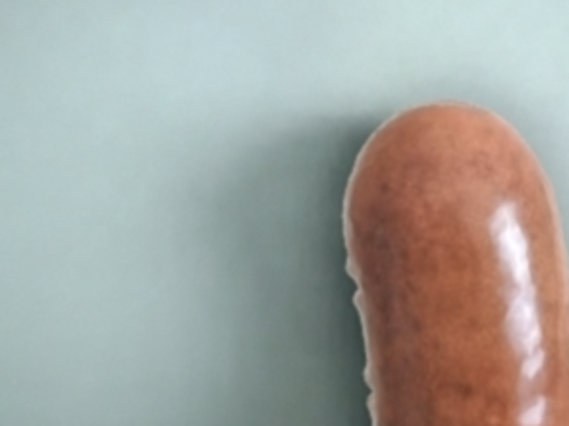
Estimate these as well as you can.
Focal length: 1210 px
The image puts the spot at pixel (311,263) at a depth of 171 mm.
The sausage located at (510,332) and the spot at pixel (483,162) are 21 mm apart.
From the lens, the sausage located at (510,332) is about 143 mm away.
The z-distance from the camera to the spot at pixel (309,95) is 169 mm.
Between the spot at pixel (170,10) and the spot at pixel (483,162), the one more in the foreground is the spot at pixel (483,162).
The spot at pixel (24,270) and the spot at pixel (311,263) are 41 mm apart.
The camera sees the spot at pixel (24,270) at a depth of 177 mm.
